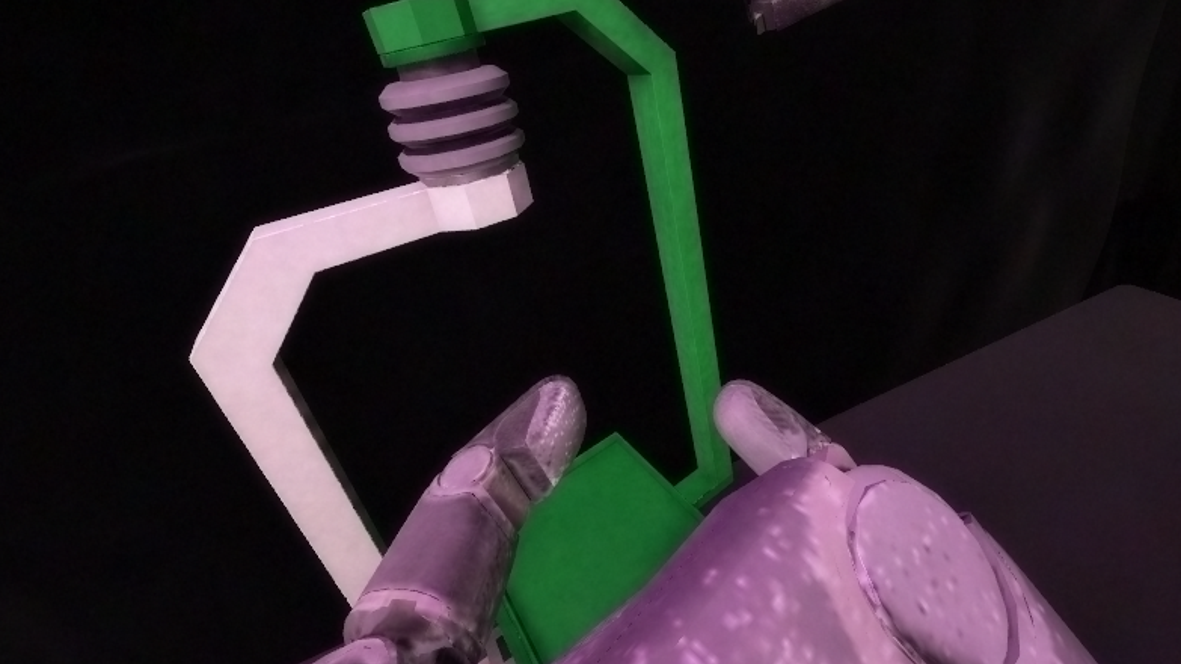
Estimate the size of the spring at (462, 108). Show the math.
Physical size ≈ 3.6 cm
Opposite edges: (387, 127), (509, 98)
Apparent size = sqrt((509 - 387)^2 + (127 - 98)^2) = 125 px
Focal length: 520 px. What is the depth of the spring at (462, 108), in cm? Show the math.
Depth = focal length * physical size / apparent size = 520 * 3.6 / 125 = 15.0 cm
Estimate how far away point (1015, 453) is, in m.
0.376
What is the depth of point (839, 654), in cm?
2.8
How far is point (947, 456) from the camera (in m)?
0.384
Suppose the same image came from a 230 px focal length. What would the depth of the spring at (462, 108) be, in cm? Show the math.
Depth = focal length * physical size / apparent size = 230 * 3.6 / 125 = 6.6 cm
